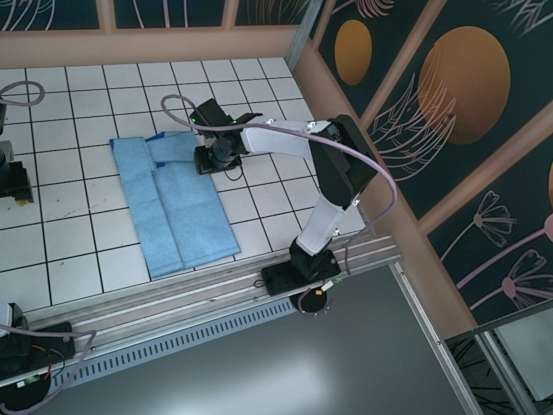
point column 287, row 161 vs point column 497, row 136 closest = point column 497, row 136
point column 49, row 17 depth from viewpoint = 40 inches
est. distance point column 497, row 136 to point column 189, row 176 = 28 inches
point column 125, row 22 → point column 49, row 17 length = 7 inches
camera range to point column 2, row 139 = 38 inches
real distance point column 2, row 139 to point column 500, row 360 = 55 inches
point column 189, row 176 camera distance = 41 inches
